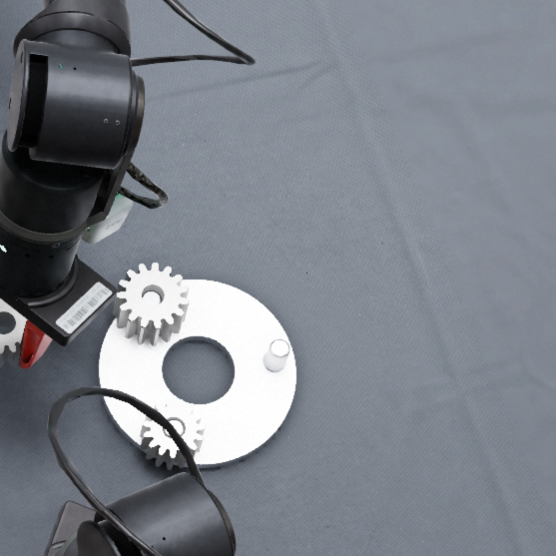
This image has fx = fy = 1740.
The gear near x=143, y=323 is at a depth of 1.18 m.
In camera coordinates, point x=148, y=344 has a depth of 1.21 m.
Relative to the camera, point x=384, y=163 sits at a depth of 1.31 m.
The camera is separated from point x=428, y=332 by 1.26 m.
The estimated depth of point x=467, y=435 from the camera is 1.23 m.
